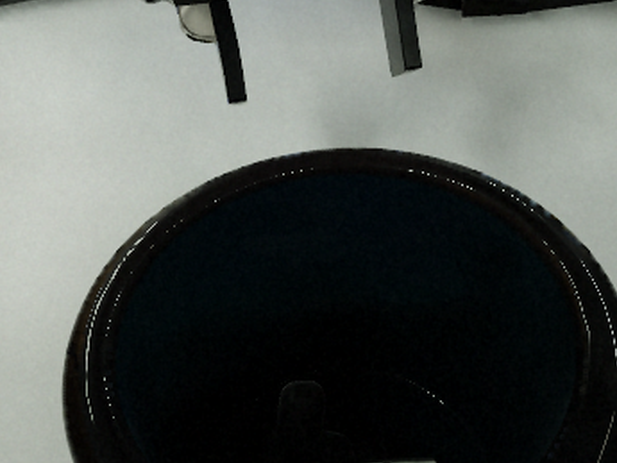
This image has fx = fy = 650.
For this image, is the camera closer to the point at x=574, y=422 or not, when compared with the point at x=406, y=410?
Yep.

What distance separates the point at x=412, y=345 from the camera? Use m.
0.190

How far is the point at x=549, y=381 from where the picture was taken? Use m.
0.131

What's the as-the-crow-flies distance from the point at x=433, y=263 to the point at x=43, y=295? Use m.
0.168

